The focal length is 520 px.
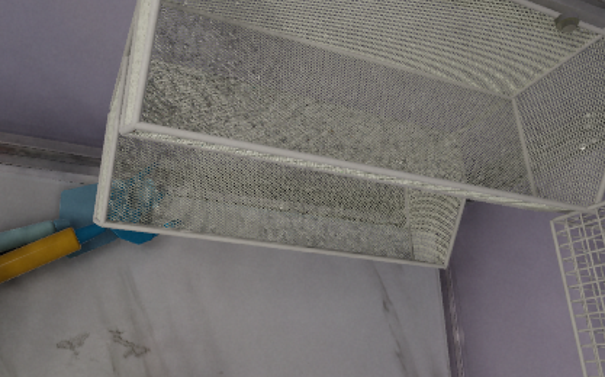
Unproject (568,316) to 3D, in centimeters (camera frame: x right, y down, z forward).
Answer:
(29.6, 14.3, 59.1)

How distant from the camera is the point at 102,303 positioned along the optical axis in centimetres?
53.8

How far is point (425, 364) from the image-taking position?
0.671 m

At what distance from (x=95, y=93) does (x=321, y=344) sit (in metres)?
0.382

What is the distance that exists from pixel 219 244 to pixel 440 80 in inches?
12.73

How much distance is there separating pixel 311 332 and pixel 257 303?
0.075 metres

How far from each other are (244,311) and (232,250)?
2.84 inches

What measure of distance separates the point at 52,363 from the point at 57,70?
0.285 m

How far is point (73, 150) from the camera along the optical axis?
24.34 inches

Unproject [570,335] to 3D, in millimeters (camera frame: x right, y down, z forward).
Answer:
(296, 162, 585)

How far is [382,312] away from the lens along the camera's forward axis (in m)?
0.672

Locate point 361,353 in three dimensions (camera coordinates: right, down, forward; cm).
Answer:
(7.2, 20.1, 64.0)

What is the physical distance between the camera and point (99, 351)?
52.2cm

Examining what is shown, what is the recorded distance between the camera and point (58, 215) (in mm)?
550

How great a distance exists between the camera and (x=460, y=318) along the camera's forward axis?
0.733 meters

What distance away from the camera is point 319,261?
66.0 cm

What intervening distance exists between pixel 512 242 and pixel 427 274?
119 mm

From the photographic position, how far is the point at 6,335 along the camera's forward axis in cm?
49.4
